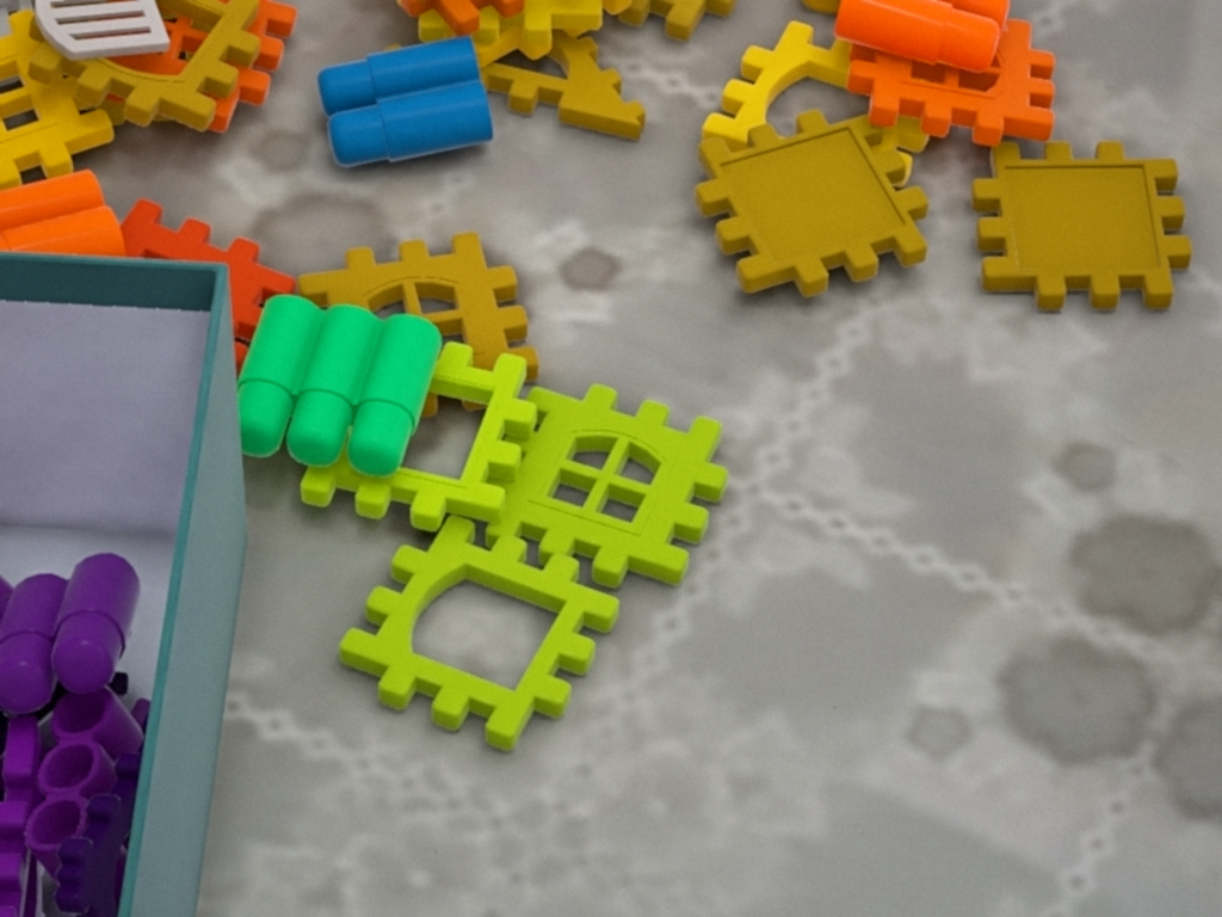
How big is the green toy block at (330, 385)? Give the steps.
True span ≈ 4.5 cm
Opposite edges: (242, 370), (424, 401)
Span in the image = √((424 − 242)² + (401 − 370)²) = 185 px
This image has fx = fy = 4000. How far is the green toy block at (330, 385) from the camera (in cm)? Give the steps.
Distance = focal length × true span ÷ span in the image = 4000 × 4.5 ÷ 185 = 97.3 cm
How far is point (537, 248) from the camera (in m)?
1.034
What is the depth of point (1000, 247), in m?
1.034
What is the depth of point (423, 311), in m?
1.019
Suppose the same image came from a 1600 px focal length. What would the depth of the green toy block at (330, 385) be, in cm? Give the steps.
Distance = focal length × true span ÷ span in the image = 1600 × 4.5 ÷ 185 = 38.9 cm
